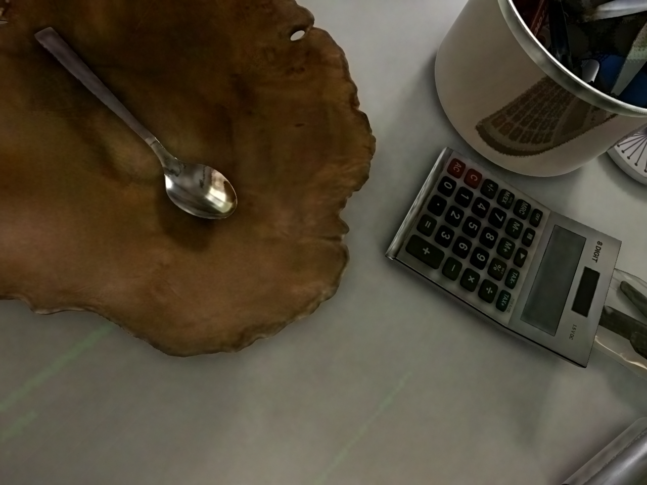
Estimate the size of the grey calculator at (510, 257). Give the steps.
True size ~ 14.3 cm
Edges: (412, 204), (602, 308)
Size in pixels = sqrt((602 - 412)**2 + (308 - 204)**2) = 217 px
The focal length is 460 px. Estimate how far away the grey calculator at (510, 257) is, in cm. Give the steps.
Distance = focal length * true size / size in pixels = 460 * 14.3 / 217 = 30.3 cm
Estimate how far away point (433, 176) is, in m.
0.32
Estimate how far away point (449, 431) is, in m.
0.28
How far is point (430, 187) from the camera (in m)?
0.32
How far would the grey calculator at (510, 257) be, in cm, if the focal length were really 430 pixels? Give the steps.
Distance = focal length * true size / size in pixels = 430 * 14.3 / 217 = 28.3 cm
